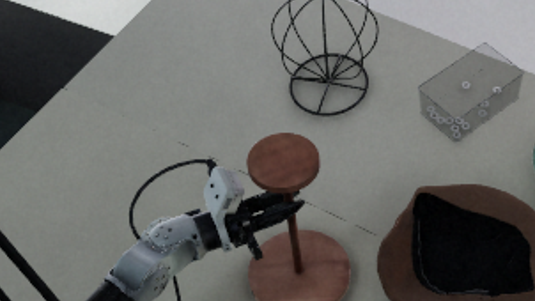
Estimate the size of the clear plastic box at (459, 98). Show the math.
Physical size ≈ 15.9 cm
Edge pixels: (430, 120), (511, 62)
Size in pixels = √((511 - 430)² + (120 - 62)²) = 100 px
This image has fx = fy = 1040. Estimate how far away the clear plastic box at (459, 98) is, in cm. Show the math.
Depth = focal length · physical size / size in pixels = 1040 · 15.9 / 100 = 165.4 cm
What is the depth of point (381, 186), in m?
1.571
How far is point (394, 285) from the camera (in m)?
1.396
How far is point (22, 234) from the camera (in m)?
1.539
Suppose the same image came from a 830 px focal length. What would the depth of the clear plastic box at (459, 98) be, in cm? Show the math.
Depth = focal length · physical size / size in pixels = 830 · 15.9 / 100 = 132.0 cm
